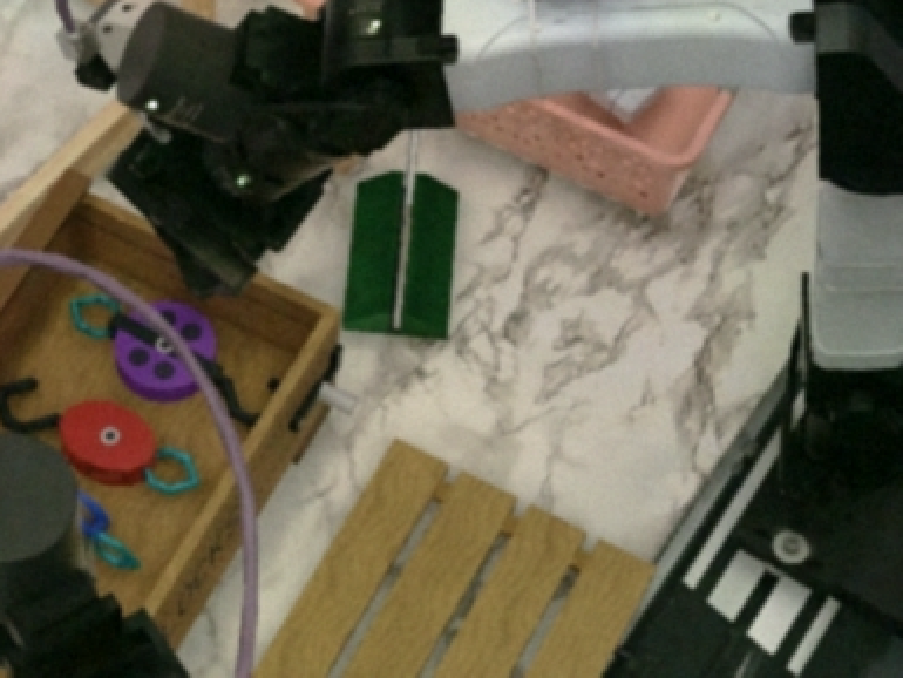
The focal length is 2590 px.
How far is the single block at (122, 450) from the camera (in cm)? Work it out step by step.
True size ≈ 13.5 cm
Opposite edges: (0, 389), (196, 487)
Size in pixels = √((196 − 0)² + (487 − 389)²) = 219 px
Depth = focal length × true size ÷ size in pixels = 2590 × 13.5 ÷ 219 = 159.7 cm
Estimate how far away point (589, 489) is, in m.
1.607
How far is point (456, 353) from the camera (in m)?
1.657
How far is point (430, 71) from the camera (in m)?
1.259
